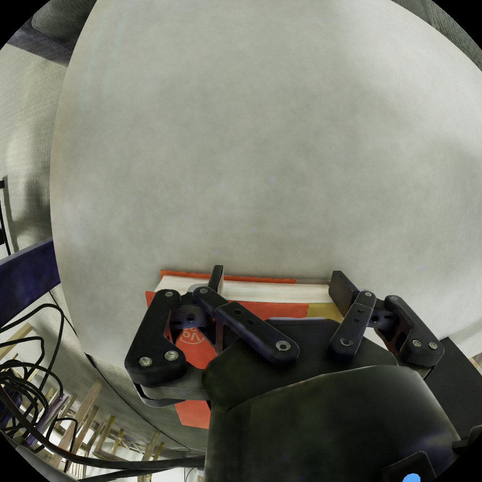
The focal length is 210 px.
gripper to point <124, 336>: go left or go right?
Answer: Looks like left.
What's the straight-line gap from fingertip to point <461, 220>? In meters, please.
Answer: Point <461, 220> is 0.248 m away.
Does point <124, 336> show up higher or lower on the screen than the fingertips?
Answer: In the shot, point <124, 336> appears lower than the fingertips.
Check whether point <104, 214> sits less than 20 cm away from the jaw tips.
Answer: Yes.
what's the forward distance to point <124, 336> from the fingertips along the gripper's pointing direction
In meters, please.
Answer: Close to 0.012 m.
